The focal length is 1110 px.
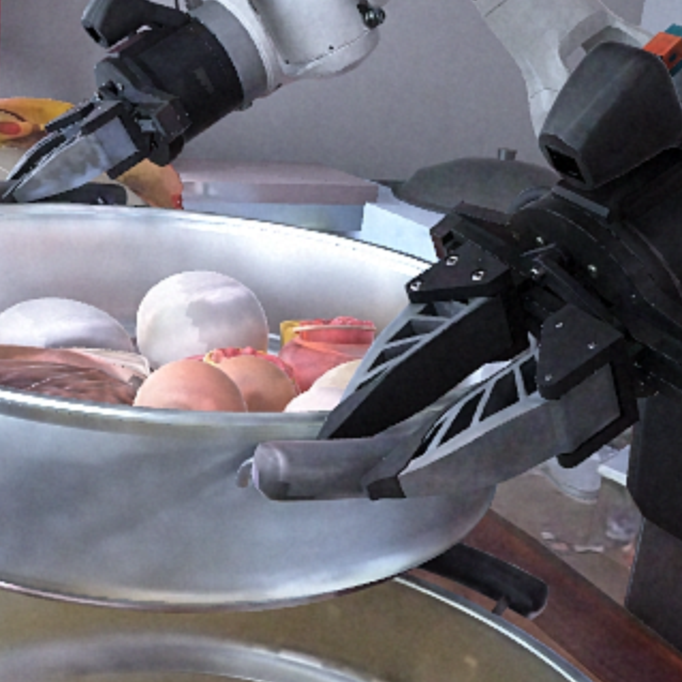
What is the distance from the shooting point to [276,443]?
0.355 metres

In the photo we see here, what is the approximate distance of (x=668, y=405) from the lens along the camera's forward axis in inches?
37.54

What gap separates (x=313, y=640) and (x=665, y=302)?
0.897ft

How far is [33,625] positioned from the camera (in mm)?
522

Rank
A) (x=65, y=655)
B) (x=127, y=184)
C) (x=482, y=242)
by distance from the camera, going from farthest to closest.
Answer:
(x=127, y=184)
(x=65, y=655)
(x=482, y=242)

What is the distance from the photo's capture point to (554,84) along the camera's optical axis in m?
1.014

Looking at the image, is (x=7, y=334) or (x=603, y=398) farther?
(x=7, y=334)

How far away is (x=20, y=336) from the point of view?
60.6 centimetres

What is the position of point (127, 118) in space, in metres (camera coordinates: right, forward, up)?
(-0.134, 0.682, 0.139)

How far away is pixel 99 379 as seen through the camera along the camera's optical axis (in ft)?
1.813

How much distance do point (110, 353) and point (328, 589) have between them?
225 millimetres

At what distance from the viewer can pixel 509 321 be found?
1.322 ft

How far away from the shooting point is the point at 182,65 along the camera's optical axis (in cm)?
70.4

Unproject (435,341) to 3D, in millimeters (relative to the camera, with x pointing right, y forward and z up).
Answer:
(32, 387, 0)

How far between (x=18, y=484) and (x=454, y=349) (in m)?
0.162

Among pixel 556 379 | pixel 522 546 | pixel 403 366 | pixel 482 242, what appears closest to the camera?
pixel 556 379

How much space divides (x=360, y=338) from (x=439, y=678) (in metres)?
0.190

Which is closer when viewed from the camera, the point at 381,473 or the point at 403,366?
the point at 381,473

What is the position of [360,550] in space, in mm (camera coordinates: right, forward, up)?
(7, 429, -80)

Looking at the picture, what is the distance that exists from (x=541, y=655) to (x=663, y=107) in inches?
9.47

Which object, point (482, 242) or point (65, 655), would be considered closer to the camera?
point (482, 242)

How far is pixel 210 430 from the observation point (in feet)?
1.260
